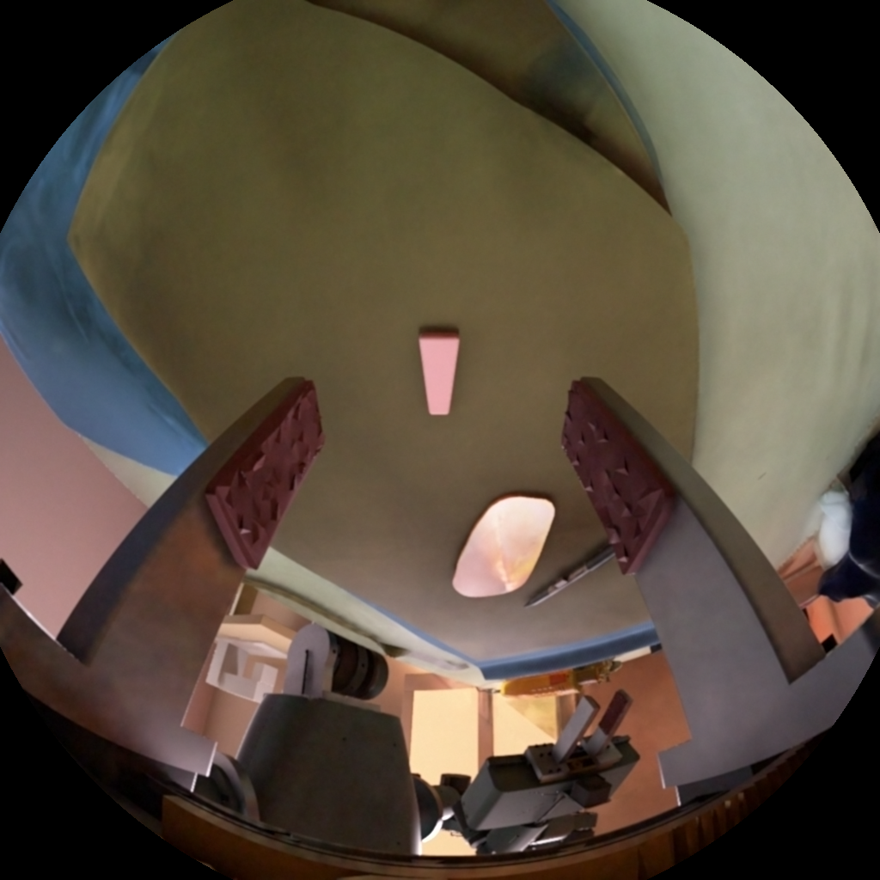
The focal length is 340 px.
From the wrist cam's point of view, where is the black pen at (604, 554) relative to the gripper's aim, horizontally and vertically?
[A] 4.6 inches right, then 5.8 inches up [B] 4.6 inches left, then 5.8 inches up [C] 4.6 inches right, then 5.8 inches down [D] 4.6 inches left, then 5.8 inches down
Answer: C
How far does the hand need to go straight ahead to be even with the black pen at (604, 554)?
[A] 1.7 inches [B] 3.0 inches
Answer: B
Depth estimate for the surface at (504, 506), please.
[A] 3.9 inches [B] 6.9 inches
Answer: B
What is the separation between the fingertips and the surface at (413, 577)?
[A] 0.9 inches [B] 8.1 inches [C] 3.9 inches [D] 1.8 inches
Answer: B
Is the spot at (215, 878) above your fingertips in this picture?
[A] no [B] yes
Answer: A
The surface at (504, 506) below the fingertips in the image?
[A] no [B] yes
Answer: B
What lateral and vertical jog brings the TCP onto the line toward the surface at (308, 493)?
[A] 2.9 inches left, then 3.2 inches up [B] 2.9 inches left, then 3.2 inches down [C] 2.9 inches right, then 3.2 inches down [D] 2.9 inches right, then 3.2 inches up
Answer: B
